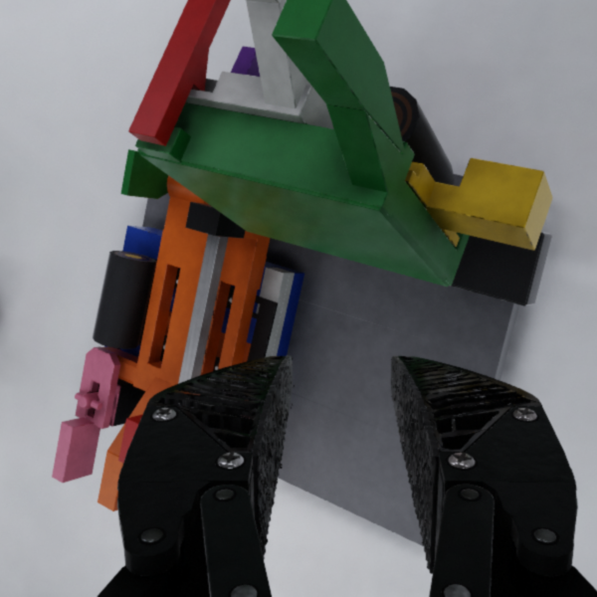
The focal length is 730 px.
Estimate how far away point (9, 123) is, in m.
0.51
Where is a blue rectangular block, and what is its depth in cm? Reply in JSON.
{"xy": [276, 287], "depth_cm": 35.9}
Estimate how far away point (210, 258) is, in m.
0.34
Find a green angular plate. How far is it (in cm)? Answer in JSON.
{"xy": [300, 180], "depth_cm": 21.9}
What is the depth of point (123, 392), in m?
0.40
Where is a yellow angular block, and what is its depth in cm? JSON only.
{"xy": [518, 199], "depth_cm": 22.0}
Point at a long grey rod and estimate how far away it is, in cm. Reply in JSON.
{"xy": [194, 336], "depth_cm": 34.1}
